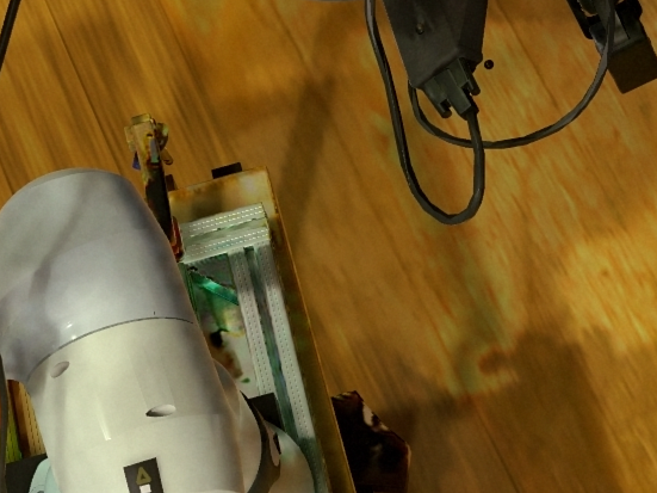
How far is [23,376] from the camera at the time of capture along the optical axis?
1.07m

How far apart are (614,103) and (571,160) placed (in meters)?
0.10

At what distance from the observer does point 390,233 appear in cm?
230.0

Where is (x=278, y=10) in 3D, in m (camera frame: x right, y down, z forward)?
(-0.068, -0.322, 2.455)

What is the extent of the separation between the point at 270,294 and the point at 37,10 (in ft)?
3.81

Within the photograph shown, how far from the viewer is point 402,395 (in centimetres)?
221.3

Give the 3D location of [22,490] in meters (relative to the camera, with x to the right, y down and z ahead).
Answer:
(-0.241, 0.192, 1.417)

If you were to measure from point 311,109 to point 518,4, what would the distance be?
0.31 m

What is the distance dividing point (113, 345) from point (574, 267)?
128.8 centimetres

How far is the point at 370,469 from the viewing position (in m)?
2.08

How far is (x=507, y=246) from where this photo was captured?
226.9cm

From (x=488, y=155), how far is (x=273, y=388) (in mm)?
946

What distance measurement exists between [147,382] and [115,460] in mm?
48

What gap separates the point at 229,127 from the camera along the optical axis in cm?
239.5

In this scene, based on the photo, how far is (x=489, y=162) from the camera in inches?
91.25

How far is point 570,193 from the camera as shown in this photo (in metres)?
2.28

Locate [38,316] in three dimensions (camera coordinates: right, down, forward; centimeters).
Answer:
(-16.5, 4.0, 102.4)

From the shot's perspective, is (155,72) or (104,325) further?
(155,72)

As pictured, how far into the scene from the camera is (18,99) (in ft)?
8.07
